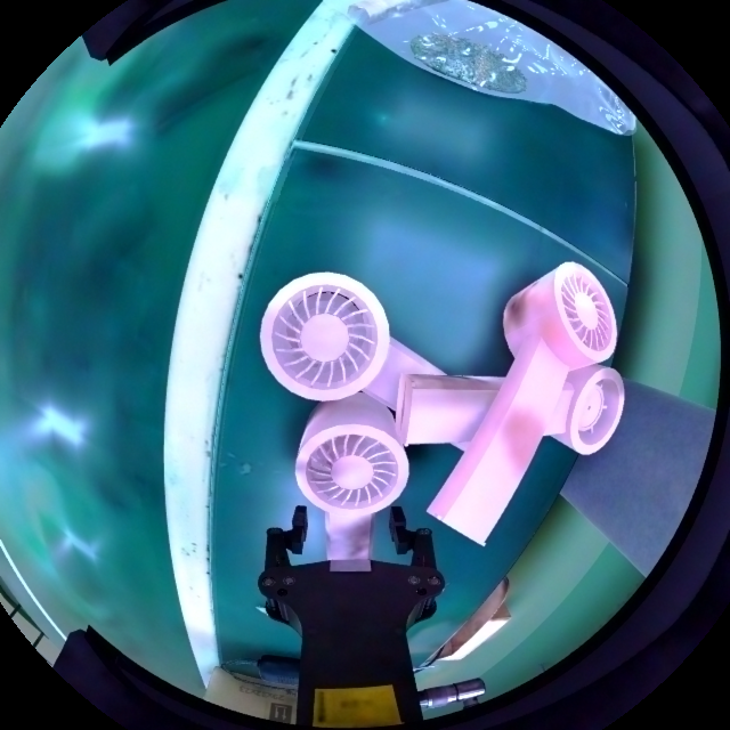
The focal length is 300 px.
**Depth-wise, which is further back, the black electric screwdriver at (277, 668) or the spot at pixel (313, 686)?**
the black electric screwdriver at (277, 668)

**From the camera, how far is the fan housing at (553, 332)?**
13.5 cm

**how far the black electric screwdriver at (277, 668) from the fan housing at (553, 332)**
46.9 cm

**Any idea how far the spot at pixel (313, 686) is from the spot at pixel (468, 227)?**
24.9 cm

